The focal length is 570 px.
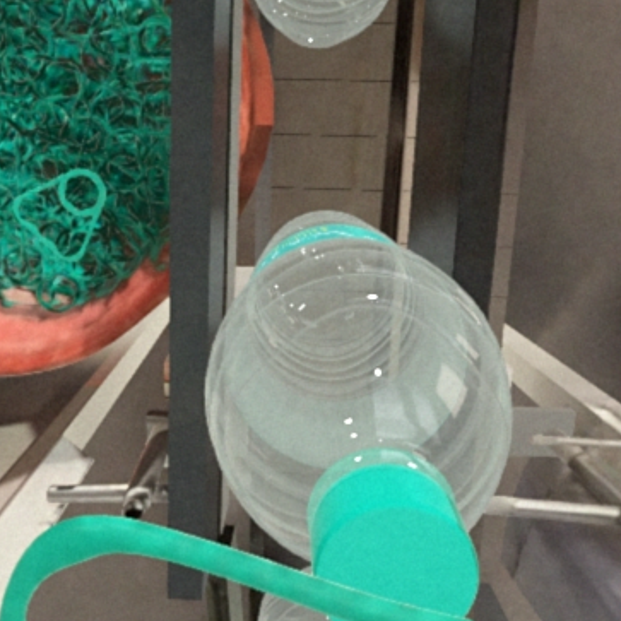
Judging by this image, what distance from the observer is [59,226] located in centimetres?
42.5

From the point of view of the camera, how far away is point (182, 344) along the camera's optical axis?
0.276m

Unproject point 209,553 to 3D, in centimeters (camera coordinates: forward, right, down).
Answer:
(5.4, -1.0, 2.3)

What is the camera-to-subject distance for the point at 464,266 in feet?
0.891

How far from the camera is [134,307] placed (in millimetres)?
392

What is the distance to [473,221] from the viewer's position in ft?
0.876

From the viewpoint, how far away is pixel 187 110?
25.1 cm

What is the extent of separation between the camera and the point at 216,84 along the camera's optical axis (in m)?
0.257

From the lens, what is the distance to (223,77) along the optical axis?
276 millimetres

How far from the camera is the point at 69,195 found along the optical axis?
0.433 metres
